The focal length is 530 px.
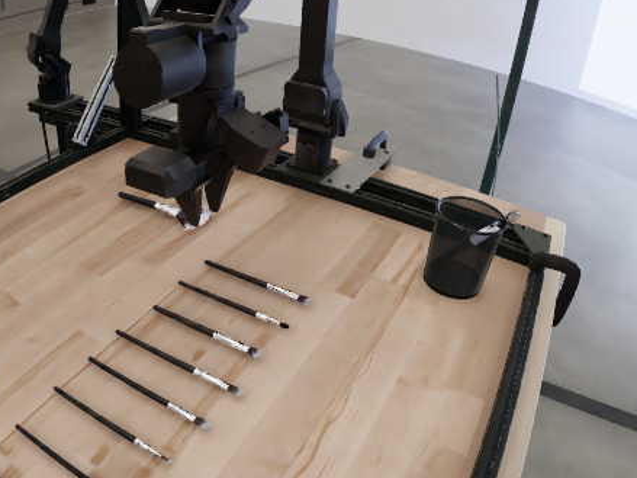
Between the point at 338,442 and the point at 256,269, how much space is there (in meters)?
0.260

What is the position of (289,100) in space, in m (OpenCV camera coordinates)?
(-0.042, -0.197, 0.740)

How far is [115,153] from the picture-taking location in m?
0.877

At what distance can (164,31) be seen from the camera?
0.404 meters

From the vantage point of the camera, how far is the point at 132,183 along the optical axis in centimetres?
47.4

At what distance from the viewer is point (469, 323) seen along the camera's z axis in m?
0.585

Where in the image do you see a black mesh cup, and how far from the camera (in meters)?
[453,239], 0.582 meters

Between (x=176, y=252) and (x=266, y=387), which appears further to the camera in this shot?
(x=176, y=252)

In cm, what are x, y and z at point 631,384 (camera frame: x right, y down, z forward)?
(108.0, 48.3, 155.2)

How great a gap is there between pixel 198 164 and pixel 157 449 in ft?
0.860

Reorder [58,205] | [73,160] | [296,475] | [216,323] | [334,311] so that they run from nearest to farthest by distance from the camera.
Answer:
[296,475], [216,323], [334,311], [58,205], [73,160]

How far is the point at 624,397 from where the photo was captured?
149.8cm

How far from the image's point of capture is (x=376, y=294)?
0.614 meters

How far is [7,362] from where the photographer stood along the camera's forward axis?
45.8 centimetres

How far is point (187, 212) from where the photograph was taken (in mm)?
554

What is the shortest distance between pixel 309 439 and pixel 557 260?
16.04 inches

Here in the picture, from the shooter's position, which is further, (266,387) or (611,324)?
(611,324)

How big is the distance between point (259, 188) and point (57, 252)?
1.048 feet
